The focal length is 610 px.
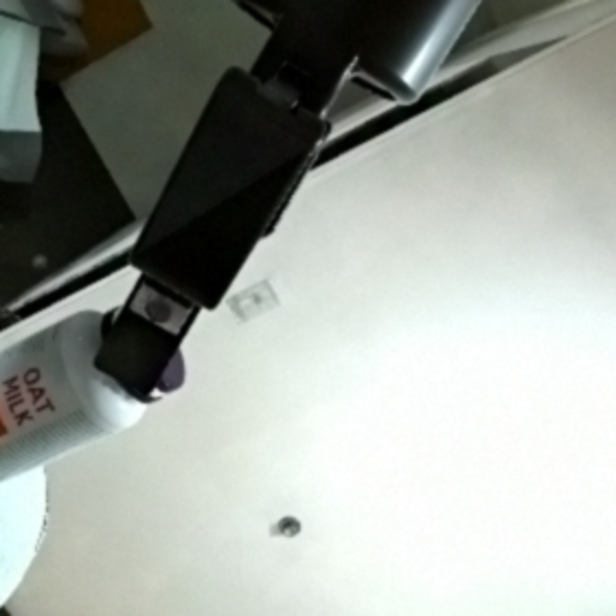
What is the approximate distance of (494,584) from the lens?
5.595 ft

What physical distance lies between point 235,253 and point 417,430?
1.469 meters

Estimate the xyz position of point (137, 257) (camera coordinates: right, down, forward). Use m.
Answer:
(-0.045, -0.014, 0.157)

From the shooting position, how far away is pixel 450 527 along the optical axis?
164.9cm

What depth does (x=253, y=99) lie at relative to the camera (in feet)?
0.448

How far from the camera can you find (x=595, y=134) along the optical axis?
1346 mm

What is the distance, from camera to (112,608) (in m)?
1.721

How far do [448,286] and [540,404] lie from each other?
382 millimetres

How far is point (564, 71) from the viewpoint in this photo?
1304 millimetres

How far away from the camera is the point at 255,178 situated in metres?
0.144

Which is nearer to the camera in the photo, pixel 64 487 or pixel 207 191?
pixel 207 191

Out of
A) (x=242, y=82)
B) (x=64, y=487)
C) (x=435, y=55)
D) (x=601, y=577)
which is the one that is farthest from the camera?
(x=601, y=577)

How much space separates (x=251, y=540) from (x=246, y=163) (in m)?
1.652

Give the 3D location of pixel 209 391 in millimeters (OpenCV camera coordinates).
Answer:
(-252, 203, 1519)

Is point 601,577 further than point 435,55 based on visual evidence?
Yes

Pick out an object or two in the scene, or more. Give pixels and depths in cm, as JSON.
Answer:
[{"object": "white bottle", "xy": [55, 419], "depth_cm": 21.4}]

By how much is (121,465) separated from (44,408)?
147.2cm

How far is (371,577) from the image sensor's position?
169.6 cm
